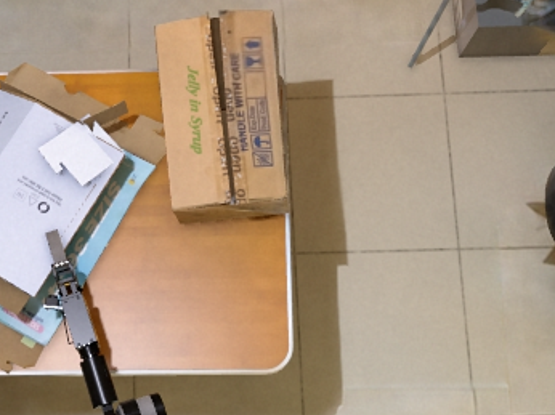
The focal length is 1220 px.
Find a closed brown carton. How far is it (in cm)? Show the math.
Position in the image: (199, 112)
Opposite edges: (214, 17), (232, 217)
Apparent size = sqrt((232 - 214)**2 + (217 - 17)**2) = 201 px
True size ~ 37.5 cm
Depth = focal length * true size / apparent size = 1220 * 37.5 / 201 = 227.6 cm
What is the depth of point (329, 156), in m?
3.073
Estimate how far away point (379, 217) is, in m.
3.022
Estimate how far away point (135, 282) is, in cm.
229.5
